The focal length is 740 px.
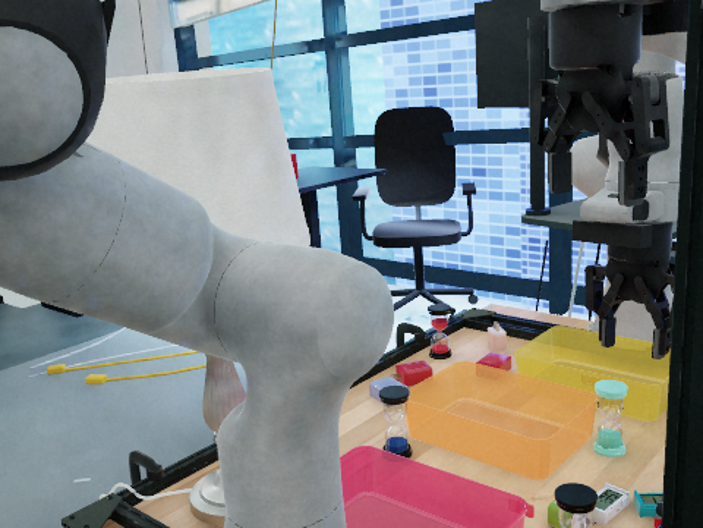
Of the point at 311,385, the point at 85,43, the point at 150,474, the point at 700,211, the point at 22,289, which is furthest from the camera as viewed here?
the point at 150,474

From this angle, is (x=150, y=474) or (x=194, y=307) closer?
(x=194, y=307)

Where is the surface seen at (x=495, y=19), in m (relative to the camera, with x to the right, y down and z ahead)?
(0.395, -0.669, 2.005)

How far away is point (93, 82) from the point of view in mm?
358

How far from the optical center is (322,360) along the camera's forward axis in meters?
0.557

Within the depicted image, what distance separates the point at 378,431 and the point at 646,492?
16.09 inches

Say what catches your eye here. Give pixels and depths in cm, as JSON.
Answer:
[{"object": "mint green hourglass", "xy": [614, 408], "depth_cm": 103.6}, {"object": "orange tray", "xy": [538, 418], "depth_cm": 117.2}]

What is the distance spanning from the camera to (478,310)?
5.436ft

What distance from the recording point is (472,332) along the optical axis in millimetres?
1588

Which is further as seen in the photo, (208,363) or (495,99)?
(495,99)

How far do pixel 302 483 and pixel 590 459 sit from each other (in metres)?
0.570

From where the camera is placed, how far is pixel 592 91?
0.604 m

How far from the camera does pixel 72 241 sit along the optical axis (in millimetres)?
453

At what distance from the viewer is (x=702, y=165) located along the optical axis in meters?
0.406

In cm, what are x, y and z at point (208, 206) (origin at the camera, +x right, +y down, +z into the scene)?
(-15.1, -6.1, 78.3)

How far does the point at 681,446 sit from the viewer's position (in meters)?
0.451

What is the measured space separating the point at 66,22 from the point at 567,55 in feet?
1.323

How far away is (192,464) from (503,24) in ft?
4.783
